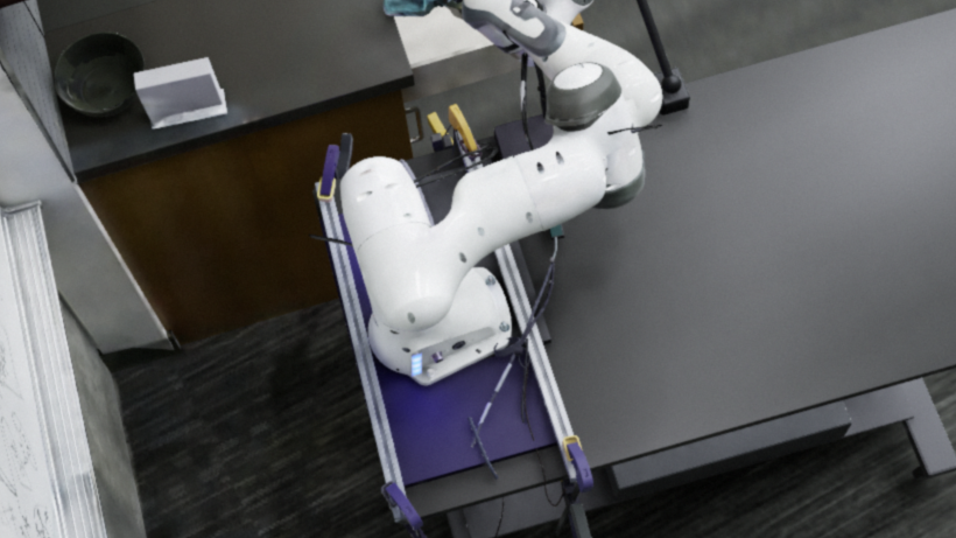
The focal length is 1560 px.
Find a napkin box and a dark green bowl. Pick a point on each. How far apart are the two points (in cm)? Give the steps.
Napkin box: pixel (180, 102), depth ≈ 270.4 cm
Dark green bowl: pixel (111, 71), depth ≈ 278.9 cm
Gap in the image plane ≈ 14.9 cm
Depth gap = 278.9 − 270.4 = 8.5 cm
Total distance = √(gap in the image plane² + depth gap²) = √(14.9² + 8.5²) = 17.2 cm
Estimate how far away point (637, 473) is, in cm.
305.1
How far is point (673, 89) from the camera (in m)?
2.546
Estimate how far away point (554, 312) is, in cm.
246.1
